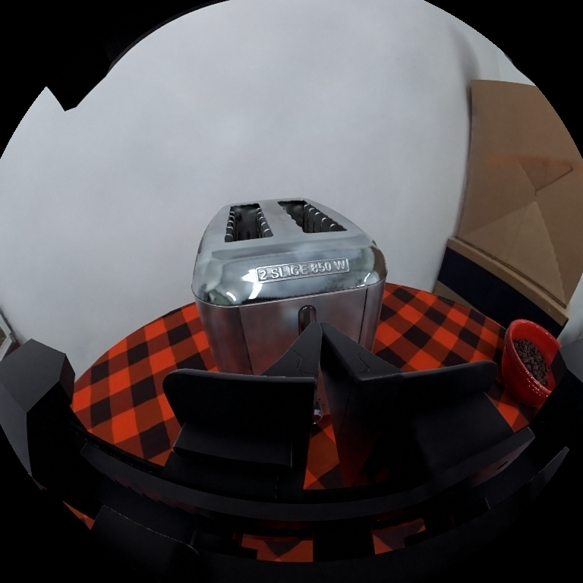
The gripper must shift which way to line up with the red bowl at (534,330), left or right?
right

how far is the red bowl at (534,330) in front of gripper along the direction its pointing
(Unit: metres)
0.094

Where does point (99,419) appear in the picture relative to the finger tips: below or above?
below

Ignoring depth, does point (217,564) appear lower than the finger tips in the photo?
yes

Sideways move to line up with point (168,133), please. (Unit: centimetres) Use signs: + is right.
-25.4

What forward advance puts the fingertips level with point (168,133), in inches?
10.8

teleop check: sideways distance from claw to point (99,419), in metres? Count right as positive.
-0.277

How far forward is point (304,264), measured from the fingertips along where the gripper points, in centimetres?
2.9

